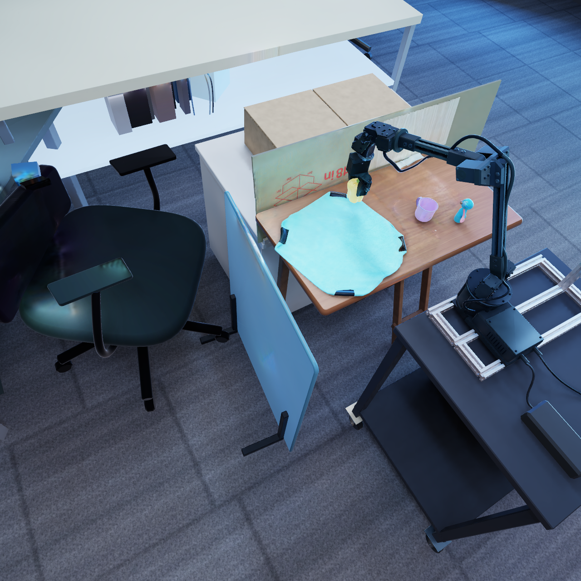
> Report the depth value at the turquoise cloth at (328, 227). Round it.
That's 1.1 m.
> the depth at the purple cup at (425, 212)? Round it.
It's 1.1 m away.
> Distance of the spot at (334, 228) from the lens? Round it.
Depth: 1.1 m.
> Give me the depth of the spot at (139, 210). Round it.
Approximately 1.4 m.
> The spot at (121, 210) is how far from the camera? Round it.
Depth: 1.4 m.
